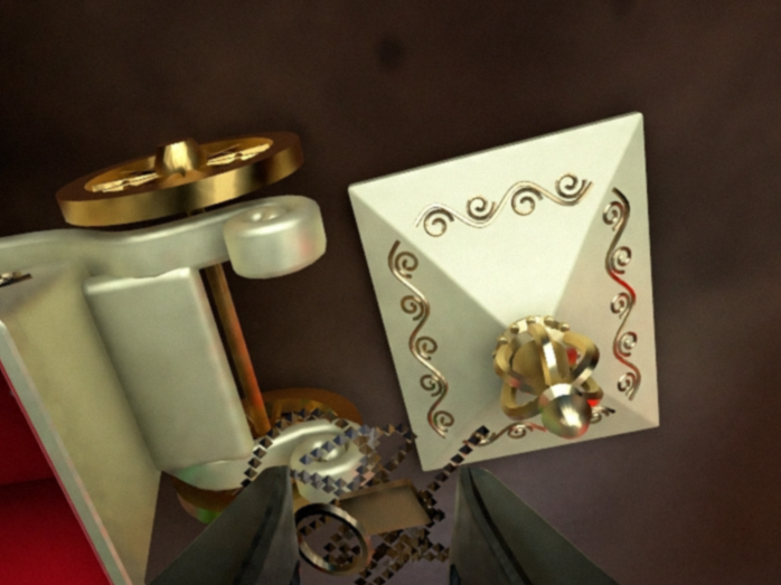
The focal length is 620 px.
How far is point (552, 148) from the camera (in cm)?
15.7
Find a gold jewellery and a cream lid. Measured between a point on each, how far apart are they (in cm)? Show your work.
Gold jewellery: pixel (369, 502), depth ≈ 7.5 cm
Cream lid: pixel (532, 331), depth ≈ 14.7 cm
Offset in the image plane ≈ 4.5 cm
Depth offset = 14.7 − 7.5 = 7.2 cm
Straight-line distance = √(offset in the image plane² + depth offset²) = √(4.5² + 7.2²) = 8.5 cm
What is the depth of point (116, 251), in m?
0.12
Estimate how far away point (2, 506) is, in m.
0.15
